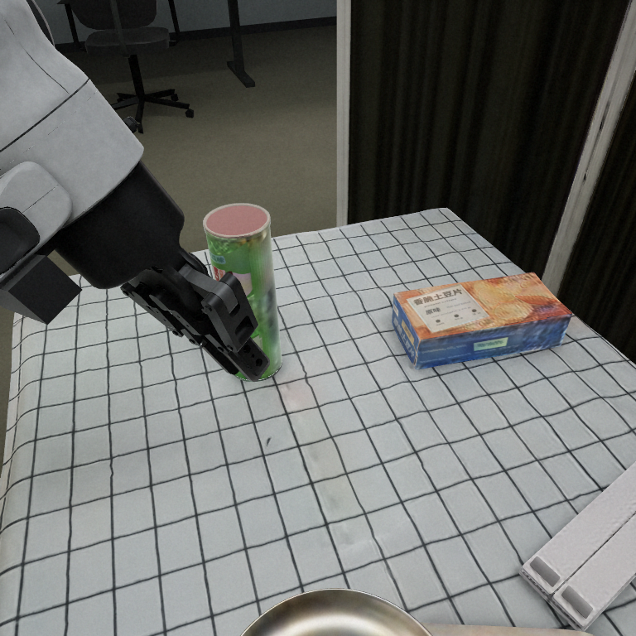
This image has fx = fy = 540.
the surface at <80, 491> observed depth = 534mm
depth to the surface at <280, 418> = 603mm
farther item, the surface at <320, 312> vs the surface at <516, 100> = the surface at <516, 100>
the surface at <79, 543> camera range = 492mm
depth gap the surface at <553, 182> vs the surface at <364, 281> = 299mm
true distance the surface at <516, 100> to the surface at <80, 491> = 983mm
